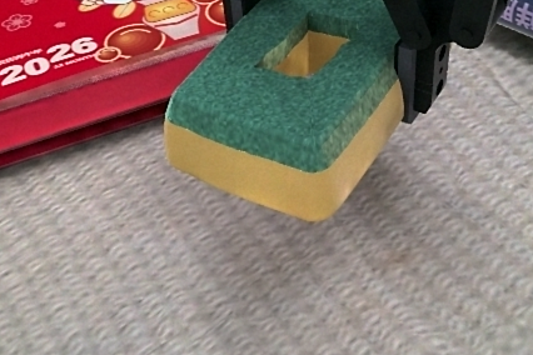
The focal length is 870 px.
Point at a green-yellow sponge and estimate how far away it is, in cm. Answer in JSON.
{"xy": [290, 154], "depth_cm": 28.8}
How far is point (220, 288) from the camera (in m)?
0.351
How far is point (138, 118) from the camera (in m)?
0.426
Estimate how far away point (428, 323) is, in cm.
32.9
